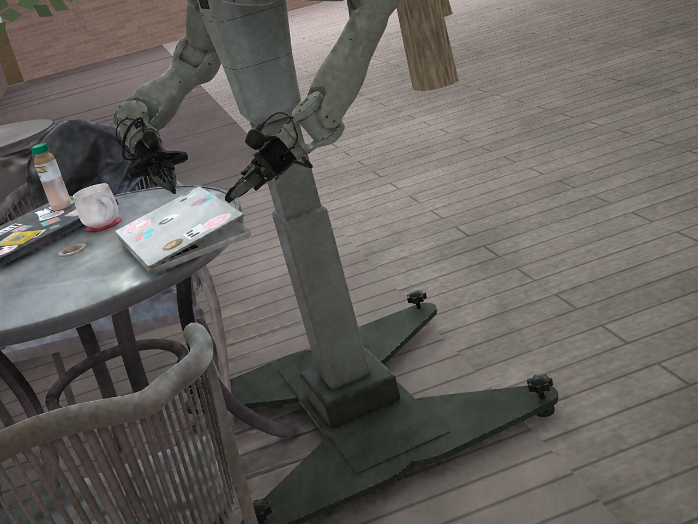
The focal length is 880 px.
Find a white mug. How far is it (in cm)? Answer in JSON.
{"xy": [97, 211], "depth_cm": 211.2}
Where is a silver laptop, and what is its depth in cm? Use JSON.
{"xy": [182, 236], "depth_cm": 181.6}
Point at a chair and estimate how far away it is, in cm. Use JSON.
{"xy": [176, 493], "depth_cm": 134.3}
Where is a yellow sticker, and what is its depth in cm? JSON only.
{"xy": [20, 238], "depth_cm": 212.9}
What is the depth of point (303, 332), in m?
3.06
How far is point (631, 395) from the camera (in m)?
2.28
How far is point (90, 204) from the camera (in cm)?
210.4
